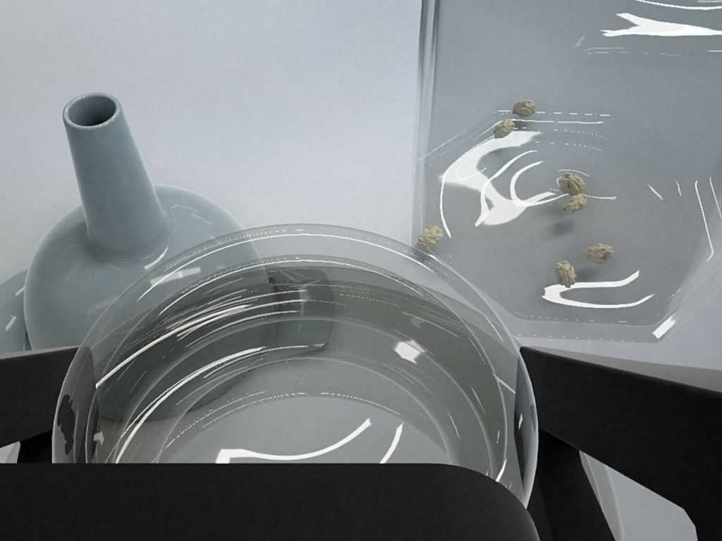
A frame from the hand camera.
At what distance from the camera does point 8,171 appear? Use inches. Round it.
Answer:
approx. 13 in
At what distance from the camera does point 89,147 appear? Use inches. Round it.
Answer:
approx. 8 in
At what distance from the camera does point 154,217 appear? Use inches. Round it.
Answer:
approx. 9 in
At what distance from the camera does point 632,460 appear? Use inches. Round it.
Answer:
approx. 3 in
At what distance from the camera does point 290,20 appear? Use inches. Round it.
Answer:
approx. 15 in
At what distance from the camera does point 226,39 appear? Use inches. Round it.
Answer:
approx. 15 in
